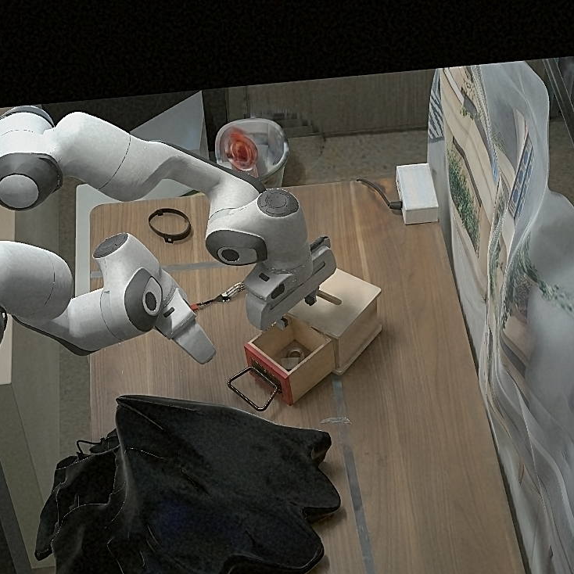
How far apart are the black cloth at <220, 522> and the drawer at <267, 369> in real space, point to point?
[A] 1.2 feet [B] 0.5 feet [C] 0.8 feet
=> [A]
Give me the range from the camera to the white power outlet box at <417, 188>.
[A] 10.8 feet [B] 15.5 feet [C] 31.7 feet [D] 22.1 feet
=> [A]
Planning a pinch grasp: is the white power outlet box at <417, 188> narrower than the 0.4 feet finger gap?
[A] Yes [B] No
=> [A]
